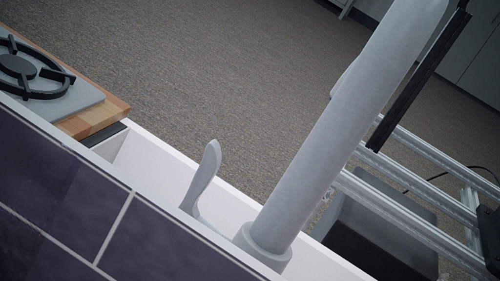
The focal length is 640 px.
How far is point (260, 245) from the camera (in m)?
0.365
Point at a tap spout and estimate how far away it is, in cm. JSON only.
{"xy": [385, 57], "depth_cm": 31.9}
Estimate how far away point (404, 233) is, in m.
0.929
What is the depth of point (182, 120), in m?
2.015
